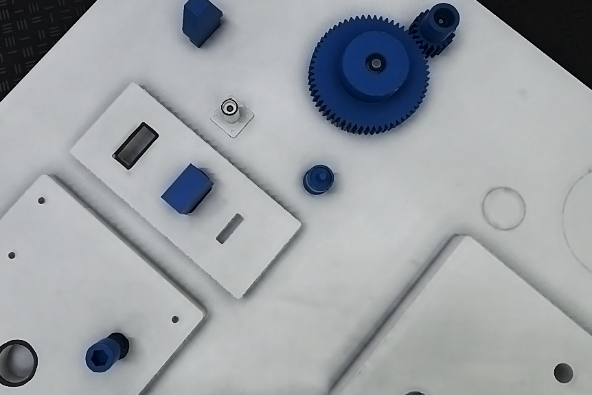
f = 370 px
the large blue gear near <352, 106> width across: 2.4in
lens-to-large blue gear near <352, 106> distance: 7.5in
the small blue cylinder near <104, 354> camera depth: 6.5in
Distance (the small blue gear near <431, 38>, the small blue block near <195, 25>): 4.7in
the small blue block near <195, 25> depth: 7.2in
